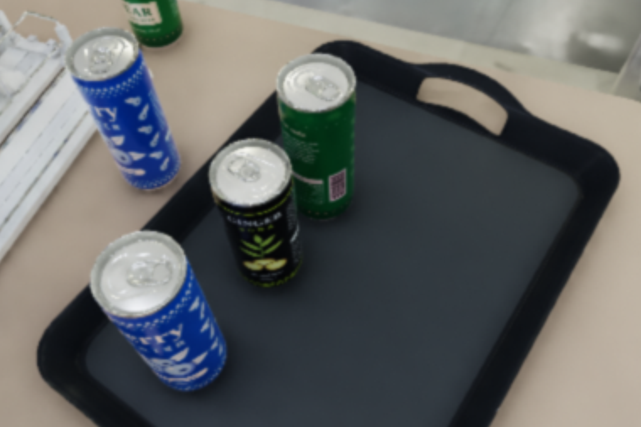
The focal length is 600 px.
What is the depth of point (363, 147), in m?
0.527
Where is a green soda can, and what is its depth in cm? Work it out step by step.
Position in the image: (326, 151)
Endpoints: (283, 137), (353, 137)
Apparent size = 353 - 283 = 70 px
Physical size ≈ 4.9 cm
Depth = focal length * physical size / apparent size = 600 * 4.9 / 70 = 42.0 cm
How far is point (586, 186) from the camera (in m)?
0.490
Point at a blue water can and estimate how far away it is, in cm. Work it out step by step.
Position in the image: (171, 328)
Endpoints: (126, 338), (198, 284)
Apparent size = sqrt((198 - 126)^2 + (338 - 284)^2) = 90 px
Physical size ≈ 5.0 cm
Depth = focal length * physical size / apparent size = 600 * 5.0 / 90 = 33.3 cm
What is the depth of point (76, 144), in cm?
53.8
